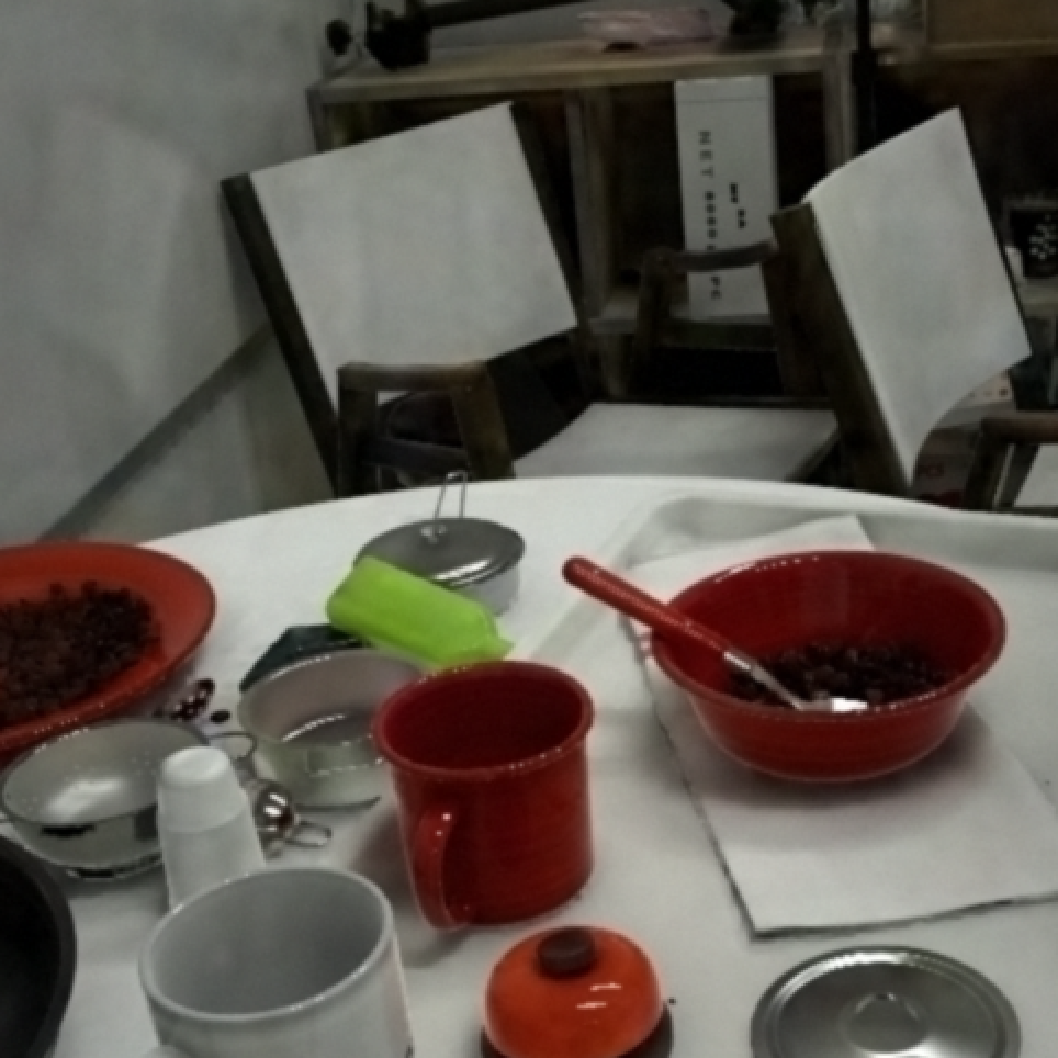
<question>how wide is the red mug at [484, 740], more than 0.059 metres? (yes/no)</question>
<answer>yes</answer>
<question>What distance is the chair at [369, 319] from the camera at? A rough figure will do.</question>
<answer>2.09 metres</answer>
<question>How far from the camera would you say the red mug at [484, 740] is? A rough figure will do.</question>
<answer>0.75 metres</answer>
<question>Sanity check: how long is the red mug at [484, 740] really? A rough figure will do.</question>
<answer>0.11 metres</answer>
